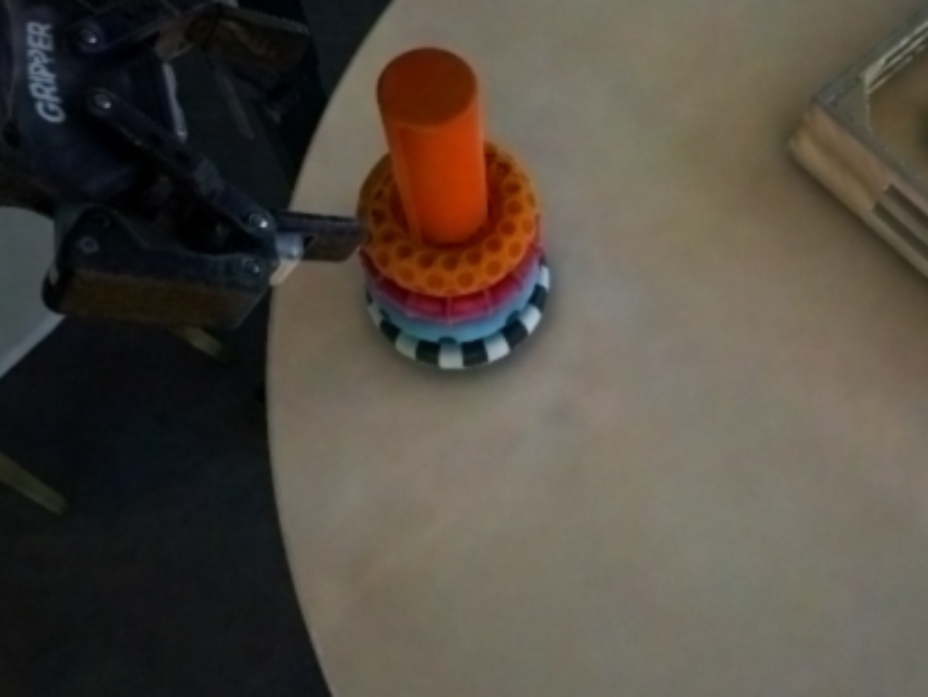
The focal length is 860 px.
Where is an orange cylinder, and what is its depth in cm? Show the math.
Position in the image: (452, 140)
Edges: (391, 153), (482, 143)
Size in the image = sqrt((482 - 391)**2 + (153 - 143)**2) = 92 px
Actual size ~ 3.8 cm
Distance from the camera = focal length * actual size / size in the image = 860 * 3.8 / 92 = 35.5 cm
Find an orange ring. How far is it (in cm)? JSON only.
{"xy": [457, 270], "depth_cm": 40.5}
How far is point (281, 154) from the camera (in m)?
1.09
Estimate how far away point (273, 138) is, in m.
1.07
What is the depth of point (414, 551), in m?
0.46
